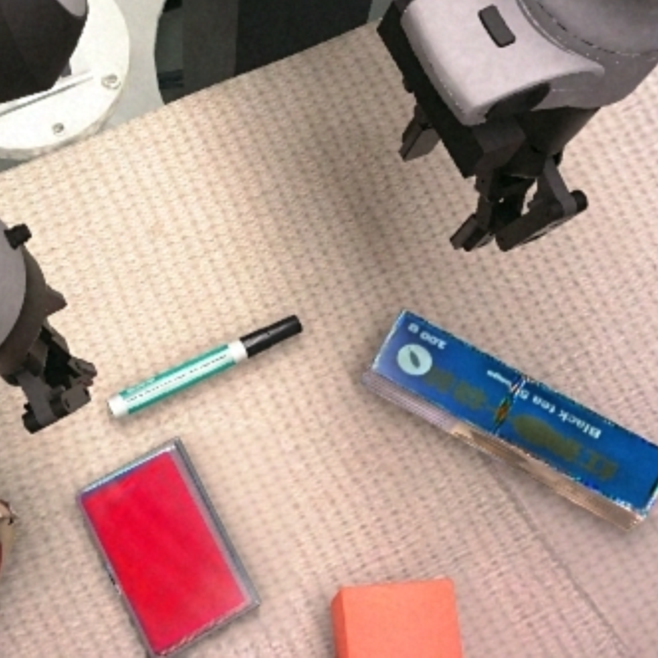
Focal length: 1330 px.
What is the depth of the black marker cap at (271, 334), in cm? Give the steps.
True size ≈ 4.4 cm
Edges: (243, 347), (299, 323)
Apparent size = √((299 - 243)² + (347 - 323)²) = 61 px
Distance = focal length · true size / apparent size = 1330 · 4.4 / 61 = 95.9 cm
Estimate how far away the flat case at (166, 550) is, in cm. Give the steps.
True size ≈ 12.5 cm
Edges: (124, 466), (208, 635)
Apparent size = √((208 - 124)² + (635 - 466)²) = 189 px
Distance = focal length · true size / apparent size = 1330 · 12.5 / 189 = 88.0 cm
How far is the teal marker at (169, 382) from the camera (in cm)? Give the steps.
True size ≈ 10.2 cm
Edges: (110, 410), (243, 349)
Apparent size = √((243 - 110)² + (410 - 349)²) = 146 px
Distance = focal length · true size / apparent size = 1330 · 10.2 / 146 = 92.9 cm
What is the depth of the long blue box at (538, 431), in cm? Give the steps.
True size ≈ 20.6 cm
Edges: (380, 345), (657, 496)
Apparent size = √((657 - 380)² + (496 - 345)²) = 315 px
Distance = focal length · true size / apparent size = 1330 · 20.6 / 315 = 87.0 cm
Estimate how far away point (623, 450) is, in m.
0.881
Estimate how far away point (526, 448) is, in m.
0.878
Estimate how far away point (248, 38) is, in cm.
122.8
